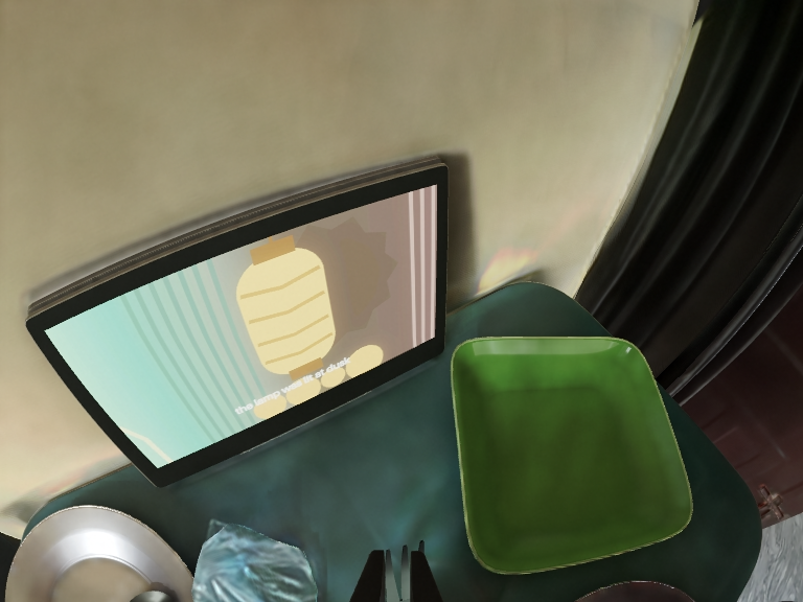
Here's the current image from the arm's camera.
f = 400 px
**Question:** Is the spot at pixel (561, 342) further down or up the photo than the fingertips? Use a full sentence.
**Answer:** In the photo, the spot at pixel (561, 342) appears further up.

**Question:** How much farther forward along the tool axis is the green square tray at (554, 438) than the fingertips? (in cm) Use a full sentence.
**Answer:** The approach-axis offset between the TCP and the green square tray at (554, 438) is 20.2 cm.

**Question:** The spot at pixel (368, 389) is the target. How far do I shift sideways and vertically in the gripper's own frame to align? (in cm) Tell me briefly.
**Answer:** It's 2.6 cm left and 8.6 cm down.

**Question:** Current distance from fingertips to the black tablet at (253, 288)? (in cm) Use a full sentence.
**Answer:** The distance from the fingertips to the black tablet is 17.0 cm.

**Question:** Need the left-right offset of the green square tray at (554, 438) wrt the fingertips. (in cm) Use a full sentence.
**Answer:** To be in line with the green square tray at (554, 438), the fingertips should slide 14.1 cm right.

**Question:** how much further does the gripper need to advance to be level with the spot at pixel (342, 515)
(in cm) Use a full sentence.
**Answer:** The remaining forward travel before the fingers are even with the spot at pixel (342, 515) is 13.8 cm.

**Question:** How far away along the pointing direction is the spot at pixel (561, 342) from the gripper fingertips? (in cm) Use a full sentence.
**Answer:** For the fingertips to be even with the spot at pixel (561, 342), the arm must advance 26.4 cm.

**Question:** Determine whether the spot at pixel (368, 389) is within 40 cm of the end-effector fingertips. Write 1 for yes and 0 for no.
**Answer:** 1

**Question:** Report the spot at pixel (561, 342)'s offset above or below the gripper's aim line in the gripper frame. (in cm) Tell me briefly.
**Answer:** Shift 7.0 cm down.

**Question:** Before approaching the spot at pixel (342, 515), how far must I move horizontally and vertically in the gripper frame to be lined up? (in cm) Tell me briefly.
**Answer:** The gripper should go 4.6 cm left and 15.9 cm down.

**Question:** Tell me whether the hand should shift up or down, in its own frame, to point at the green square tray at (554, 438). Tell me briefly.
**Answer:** Shift down.

